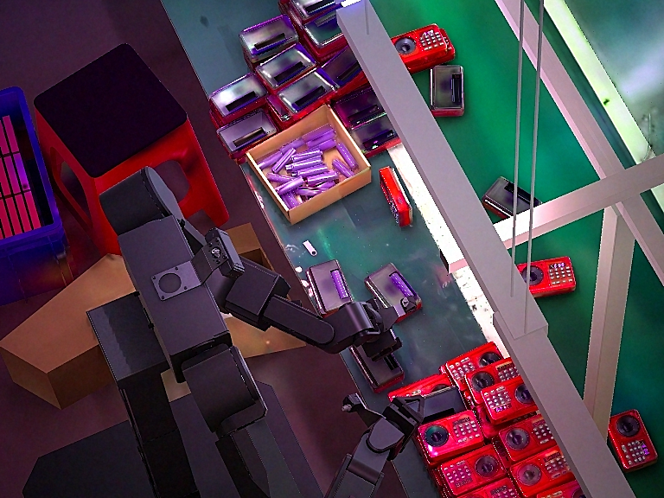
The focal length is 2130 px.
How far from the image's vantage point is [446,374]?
4192 millimetres

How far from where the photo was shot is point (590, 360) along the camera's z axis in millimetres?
3596

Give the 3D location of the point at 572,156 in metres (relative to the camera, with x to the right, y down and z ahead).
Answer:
(0.509, -0.194, 4.490)

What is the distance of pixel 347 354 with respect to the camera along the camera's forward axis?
14.094 ft

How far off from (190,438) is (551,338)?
0.928 metres

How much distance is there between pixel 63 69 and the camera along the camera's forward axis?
5.555m

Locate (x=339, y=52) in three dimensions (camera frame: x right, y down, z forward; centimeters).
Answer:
(1.6, -41.9, 452.6)

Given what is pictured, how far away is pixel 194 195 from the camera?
5.142 metres

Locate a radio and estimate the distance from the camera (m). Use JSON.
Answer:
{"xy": [255, 48], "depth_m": 4.501}

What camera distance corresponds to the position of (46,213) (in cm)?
534.5

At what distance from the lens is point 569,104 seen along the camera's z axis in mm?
3163

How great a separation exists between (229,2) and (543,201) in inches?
33.65

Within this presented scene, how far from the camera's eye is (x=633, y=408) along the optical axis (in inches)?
165.68

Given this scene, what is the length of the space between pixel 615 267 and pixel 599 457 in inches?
22.67

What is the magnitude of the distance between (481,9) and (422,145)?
1.773 meters

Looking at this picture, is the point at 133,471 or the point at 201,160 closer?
the point at 133,471

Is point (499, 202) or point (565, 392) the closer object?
point (565, 392)

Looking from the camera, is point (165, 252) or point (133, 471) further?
point (133, 471)
